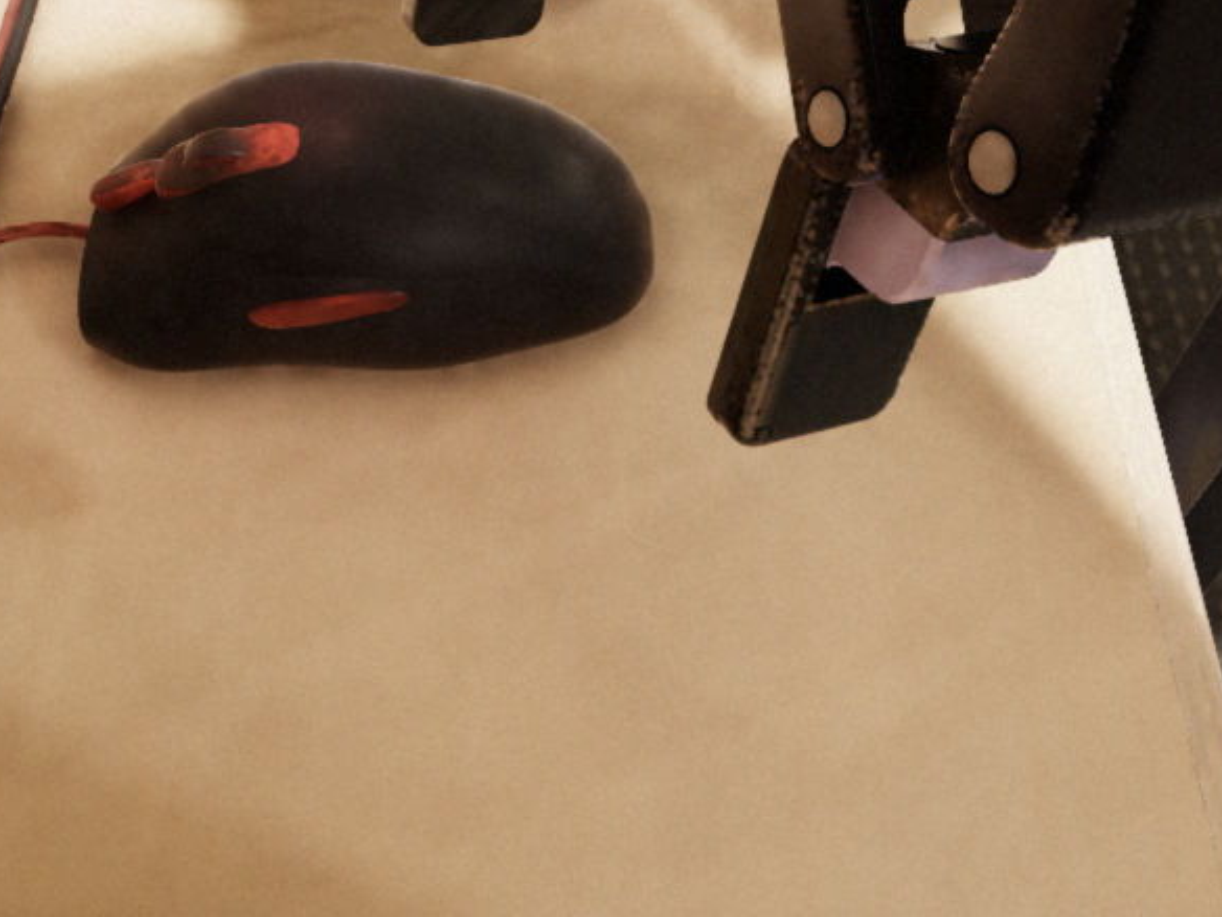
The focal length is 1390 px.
The computer mouse: how long? Answer: 116 mm
Wider than 120 mm? I mean the computer mouse. True or false? Answer: False
